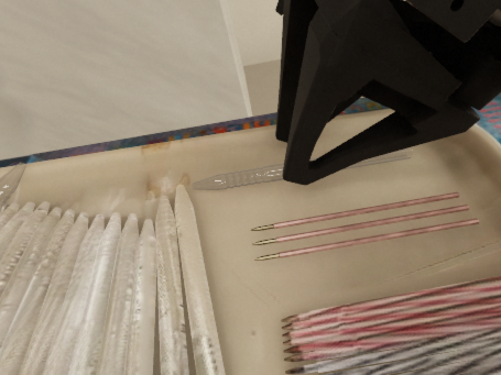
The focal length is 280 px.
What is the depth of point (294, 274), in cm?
12.9
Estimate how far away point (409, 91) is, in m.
0.085
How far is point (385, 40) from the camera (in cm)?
7.2
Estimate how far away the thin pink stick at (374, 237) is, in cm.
13.3
